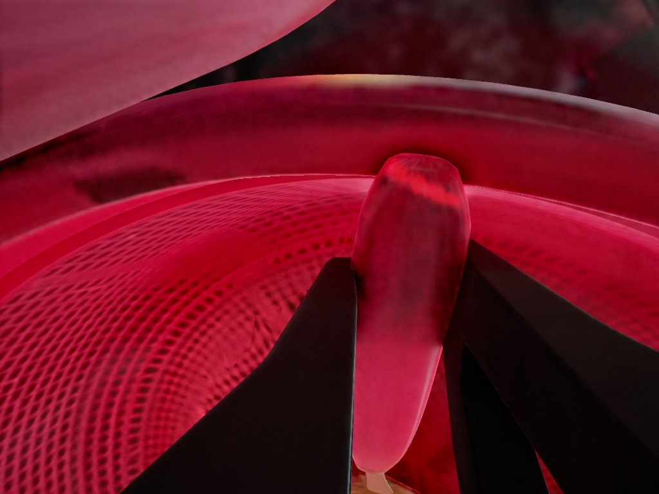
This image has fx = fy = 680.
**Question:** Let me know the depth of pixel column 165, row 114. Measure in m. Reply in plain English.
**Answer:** Approximately 0.076m.

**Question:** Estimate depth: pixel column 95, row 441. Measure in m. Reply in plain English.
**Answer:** Close to 0.202m.

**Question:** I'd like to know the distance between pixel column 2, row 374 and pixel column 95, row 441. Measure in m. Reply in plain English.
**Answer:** The distance is about 0.059m.

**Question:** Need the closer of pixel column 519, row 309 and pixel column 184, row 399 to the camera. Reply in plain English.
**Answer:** Pixel column 519, row 309 is the nearer one.

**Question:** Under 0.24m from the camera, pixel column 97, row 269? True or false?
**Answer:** true

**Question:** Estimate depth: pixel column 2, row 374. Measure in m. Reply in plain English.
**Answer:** 0.151m.

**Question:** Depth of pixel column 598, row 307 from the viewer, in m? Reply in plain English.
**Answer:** Its depth is about 0.166m.

